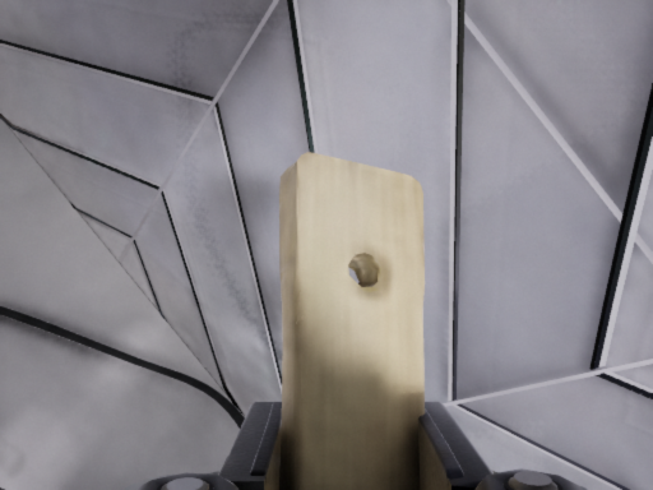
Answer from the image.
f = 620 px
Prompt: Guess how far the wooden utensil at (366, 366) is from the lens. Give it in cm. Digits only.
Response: 9.5

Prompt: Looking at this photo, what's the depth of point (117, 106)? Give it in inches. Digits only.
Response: 11.4

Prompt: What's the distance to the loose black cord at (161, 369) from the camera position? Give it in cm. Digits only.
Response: 34.9

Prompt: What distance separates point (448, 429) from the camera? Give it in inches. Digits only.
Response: 3.6

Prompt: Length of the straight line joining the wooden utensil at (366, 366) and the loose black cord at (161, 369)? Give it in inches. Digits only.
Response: 10.9

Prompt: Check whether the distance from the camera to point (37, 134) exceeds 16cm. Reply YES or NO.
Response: YES

